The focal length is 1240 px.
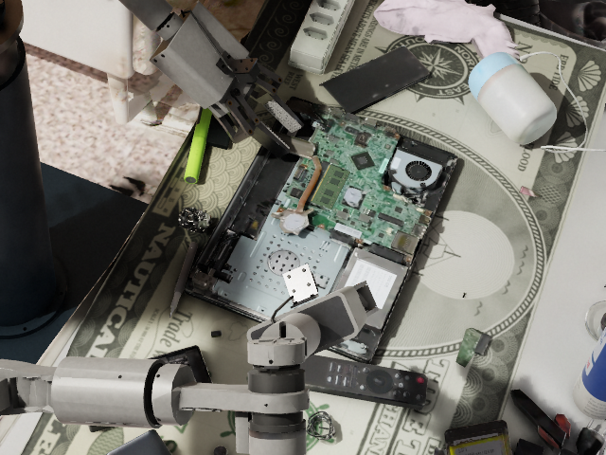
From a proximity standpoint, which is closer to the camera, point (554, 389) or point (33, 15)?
point (554, 389)

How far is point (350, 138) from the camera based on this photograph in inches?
64.71

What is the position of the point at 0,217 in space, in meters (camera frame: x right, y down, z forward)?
(-0.436, -0.014, 1.790)

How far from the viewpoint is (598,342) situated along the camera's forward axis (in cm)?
137.8

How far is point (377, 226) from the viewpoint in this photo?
5.129 feet

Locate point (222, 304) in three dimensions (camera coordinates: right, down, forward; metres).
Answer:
(-0.097, 0.092, 1.488)

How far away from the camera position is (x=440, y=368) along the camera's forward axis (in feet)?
4.84

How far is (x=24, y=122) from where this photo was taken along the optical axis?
5.531 ft

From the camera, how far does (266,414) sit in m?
0.98

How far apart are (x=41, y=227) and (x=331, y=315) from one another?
0.89 meters

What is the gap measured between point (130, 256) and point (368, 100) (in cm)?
40.8

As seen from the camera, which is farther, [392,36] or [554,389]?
[392,36]

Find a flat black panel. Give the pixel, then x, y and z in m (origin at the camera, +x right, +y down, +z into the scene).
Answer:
[381,77], at (0.109, -0.210, 1.736)

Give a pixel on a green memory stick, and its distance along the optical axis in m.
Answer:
[329, 192], 1.584 m

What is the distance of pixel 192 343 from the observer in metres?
1.47

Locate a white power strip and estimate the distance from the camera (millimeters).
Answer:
[311, 41], 1726 millimeters

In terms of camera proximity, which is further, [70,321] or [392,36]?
[392,36]

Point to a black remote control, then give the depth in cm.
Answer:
[354,378], 143.6 cm

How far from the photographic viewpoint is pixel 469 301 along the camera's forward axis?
5.033 feet

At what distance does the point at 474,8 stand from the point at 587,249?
1.377 ft

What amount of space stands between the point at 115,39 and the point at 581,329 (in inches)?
46.85
